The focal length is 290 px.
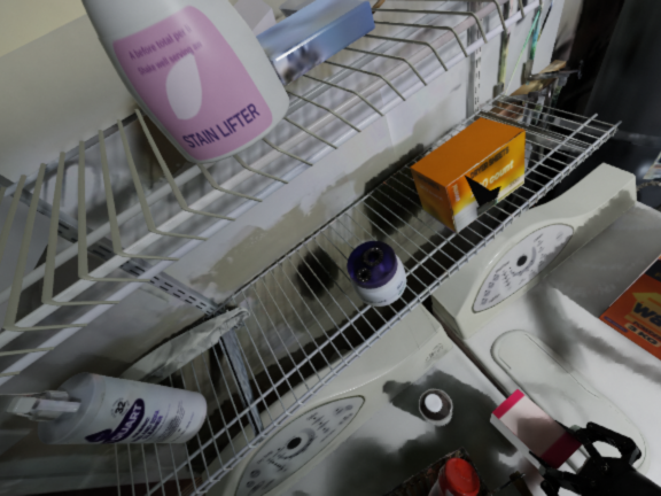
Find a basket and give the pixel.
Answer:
(520, 481)

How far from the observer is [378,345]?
73.5 centimetres

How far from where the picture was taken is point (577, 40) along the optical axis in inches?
34.06

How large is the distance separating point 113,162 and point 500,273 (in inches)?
31.46

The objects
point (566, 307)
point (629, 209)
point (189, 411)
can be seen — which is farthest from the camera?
point (629, 209)

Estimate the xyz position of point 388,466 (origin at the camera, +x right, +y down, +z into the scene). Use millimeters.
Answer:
(139, 502, 649)

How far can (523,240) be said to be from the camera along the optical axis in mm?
666

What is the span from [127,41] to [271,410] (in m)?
0.687

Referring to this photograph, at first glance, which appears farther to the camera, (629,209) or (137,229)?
(629,209)

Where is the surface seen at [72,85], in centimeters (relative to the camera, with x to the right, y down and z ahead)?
(-31.2, -20.1, 40.4)

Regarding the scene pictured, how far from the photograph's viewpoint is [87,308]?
0.579m

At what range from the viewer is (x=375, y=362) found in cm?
70.8

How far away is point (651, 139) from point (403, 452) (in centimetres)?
109.8

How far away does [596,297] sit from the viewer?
0.652 metres

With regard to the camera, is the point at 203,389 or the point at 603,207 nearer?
the point at 603,207

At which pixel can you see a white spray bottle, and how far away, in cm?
(116, 398), 42.8 cm

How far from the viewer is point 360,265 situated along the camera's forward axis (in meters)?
0.503

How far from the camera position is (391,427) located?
688 mm

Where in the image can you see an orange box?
[488, 145]

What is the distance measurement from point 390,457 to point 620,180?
3.137ft
